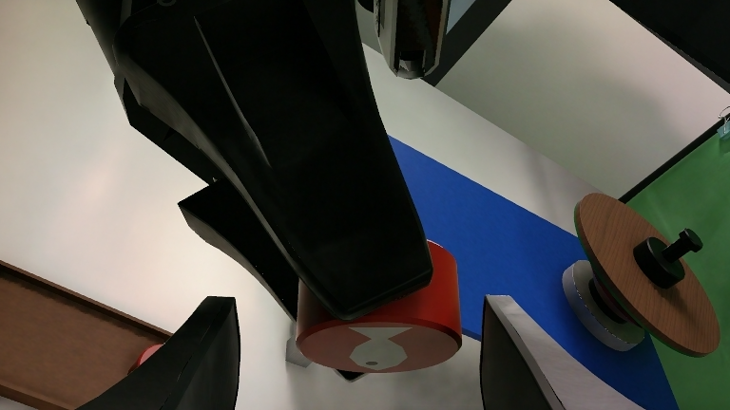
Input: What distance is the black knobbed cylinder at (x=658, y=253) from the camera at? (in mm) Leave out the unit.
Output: 553
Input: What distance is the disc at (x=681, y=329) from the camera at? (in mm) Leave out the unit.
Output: 529
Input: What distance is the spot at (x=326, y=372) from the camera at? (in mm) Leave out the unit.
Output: 537
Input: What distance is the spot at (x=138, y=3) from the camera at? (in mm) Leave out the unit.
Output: 158
